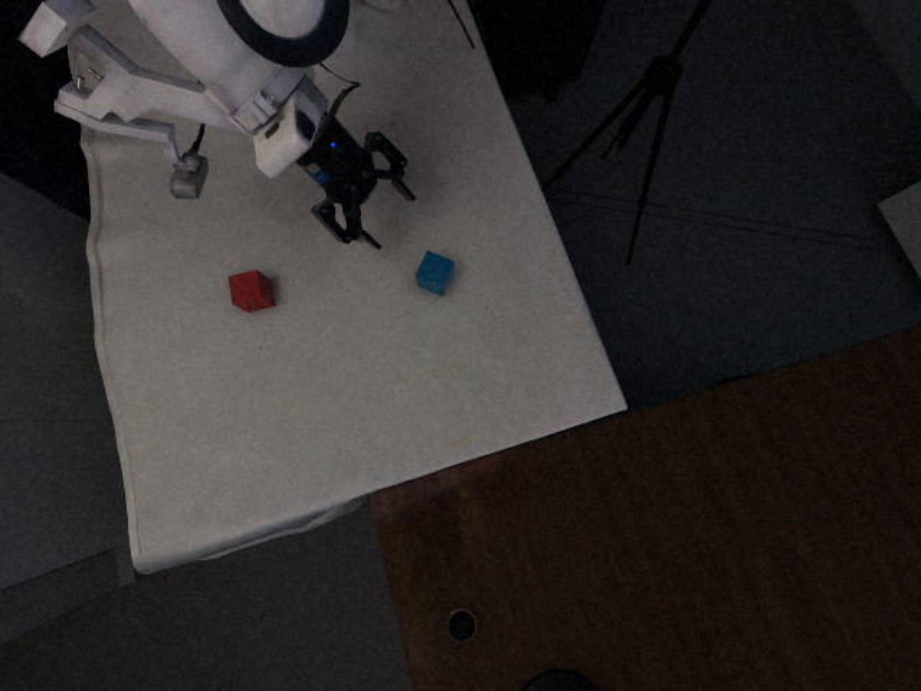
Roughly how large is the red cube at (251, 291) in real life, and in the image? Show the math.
True span ≈ 6.7 cm
Edge pixels: (247, 272), (255, 310)
Span in pixels = sqrt((255 - 247)^2 + (310 - 272)^2) = 39 px
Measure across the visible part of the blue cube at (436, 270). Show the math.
True span ≈ 6.0 cm
Edge pixels: (427, 289), (443, 257)
Span in pixels = sqrt((443 - 427)^2 + (289 - 257)^2) = 36 px
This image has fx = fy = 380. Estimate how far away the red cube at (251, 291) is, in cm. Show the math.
Depth = focal length * true span / span in pixels = 380 * 6.7 / 39 = 65.3 cm
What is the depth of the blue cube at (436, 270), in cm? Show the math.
Depth = focal length * true span / span in pixels = 380 * 6.0 / 36 = 63.3 cm
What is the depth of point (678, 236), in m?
1.504
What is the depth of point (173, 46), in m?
0.353
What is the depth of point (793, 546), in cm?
61.1
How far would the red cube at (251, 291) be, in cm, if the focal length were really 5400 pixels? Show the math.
Depth = focal length * true span / span in pixels = 5400 * 6.7 / 39 = 927.7 cm
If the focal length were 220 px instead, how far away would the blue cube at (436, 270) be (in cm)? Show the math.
Depth = focal length * true span / span in pixels = 220 * 6.0 / 36 = 36.7 cm
